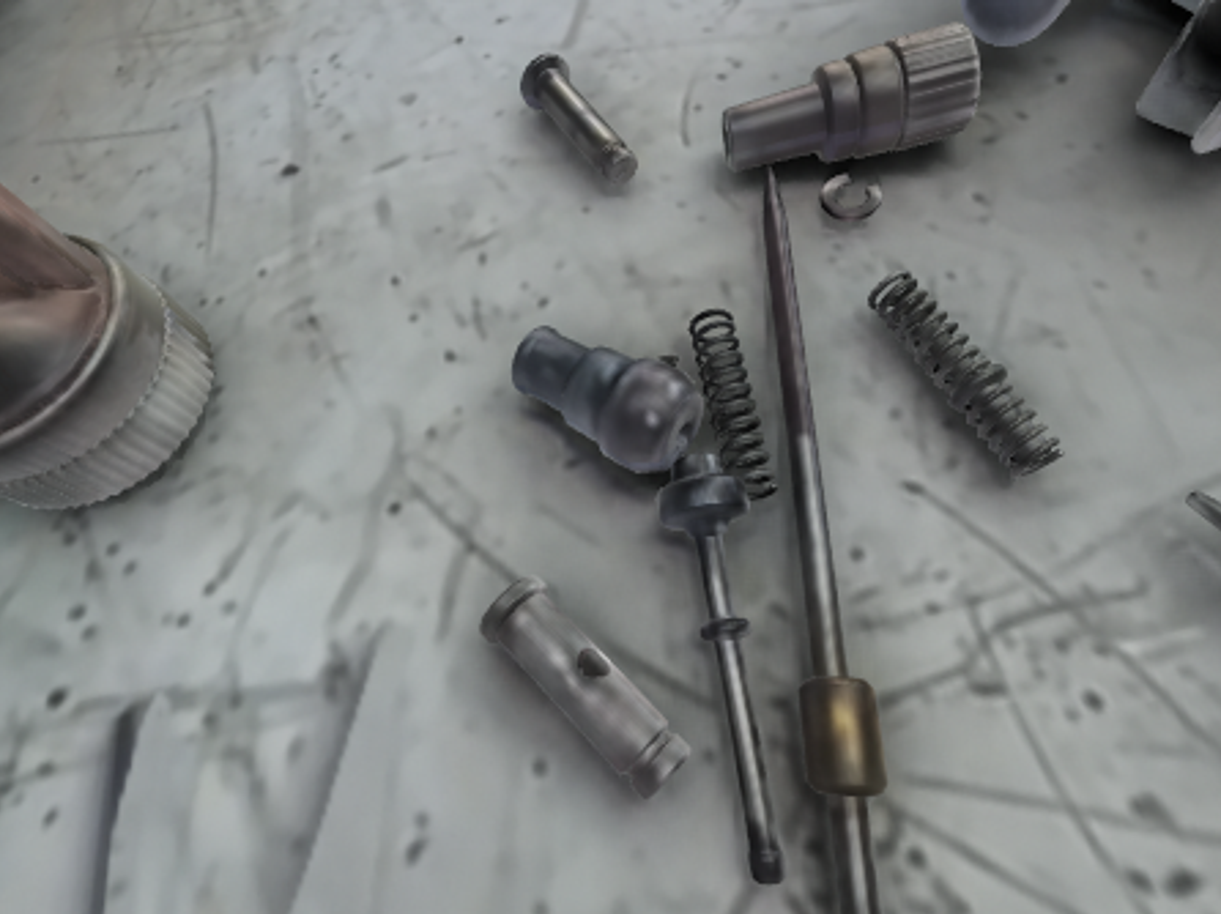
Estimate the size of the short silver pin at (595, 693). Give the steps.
True size ≈ 2.5 cm
Edges: (500, 597), (673, 772)
Size in the image = √((673 − 500)² + (772 − 597)²) = 246 px
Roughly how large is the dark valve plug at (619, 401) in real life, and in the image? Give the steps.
True size ≈ 2.5 cm
Edges: (516, 350), (695, 439)
Size in the image = √((695 − 516)² + (439 − 350)²) = 200 px
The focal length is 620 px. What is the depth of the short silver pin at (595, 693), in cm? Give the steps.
Depth = focal length × true size / size in the image = 620 × 2.5 / 246 = 6.3 cm
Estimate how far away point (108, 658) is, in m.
0.080
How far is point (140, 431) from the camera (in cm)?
8.4
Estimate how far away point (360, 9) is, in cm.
12.7
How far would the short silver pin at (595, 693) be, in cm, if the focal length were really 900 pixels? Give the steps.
Depth = focal length × true size / size in the image = 900 × 2.5 / 246 = 9.1 cm
